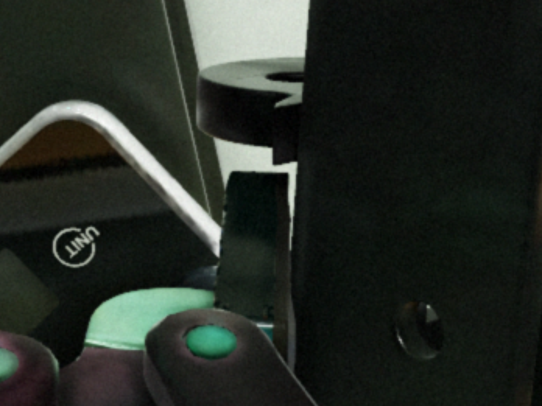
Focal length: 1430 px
### Give the depth of the point at (22,176) relative to the camera. (Unit: m)
0.342 m

### What's farther from the viewpoint: the point at (38,196) or the point at (298,347)?
the point at (38,196)

### How far does the point at (494,381) lie from the point of view of this shot (m)?
0.138 m

